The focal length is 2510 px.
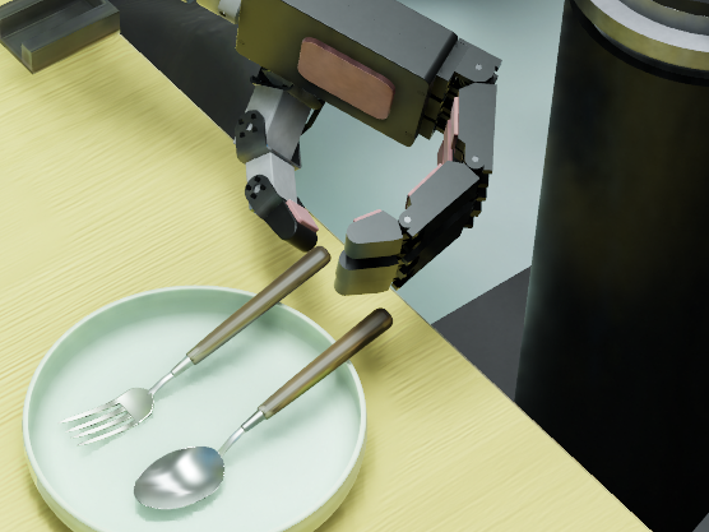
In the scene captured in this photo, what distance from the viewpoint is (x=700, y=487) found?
5.732 feet

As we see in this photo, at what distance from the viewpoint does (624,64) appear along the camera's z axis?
4.833 feet

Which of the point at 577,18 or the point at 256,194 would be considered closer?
the point at 577,18

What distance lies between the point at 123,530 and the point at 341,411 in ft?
0.52

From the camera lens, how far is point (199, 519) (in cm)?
151.0

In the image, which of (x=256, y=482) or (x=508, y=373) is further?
(x=508, y=373)

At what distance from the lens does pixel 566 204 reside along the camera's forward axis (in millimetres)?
1590

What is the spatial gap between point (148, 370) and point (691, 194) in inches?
14.11

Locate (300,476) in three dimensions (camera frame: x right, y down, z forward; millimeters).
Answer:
(-33, 128, 1536)

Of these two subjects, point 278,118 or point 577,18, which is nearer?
point 577,18

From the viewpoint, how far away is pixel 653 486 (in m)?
1.73

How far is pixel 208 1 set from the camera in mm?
1571

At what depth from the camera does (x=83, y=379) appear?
1.58m

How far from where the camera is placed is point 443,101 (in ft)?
5.11

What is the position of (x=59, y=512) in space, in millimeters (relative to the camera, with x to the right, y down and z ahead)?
(-174, 145, 1482)

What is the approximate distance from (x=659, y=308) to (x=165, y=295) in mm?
315

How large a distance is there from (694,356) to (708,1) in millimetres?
293
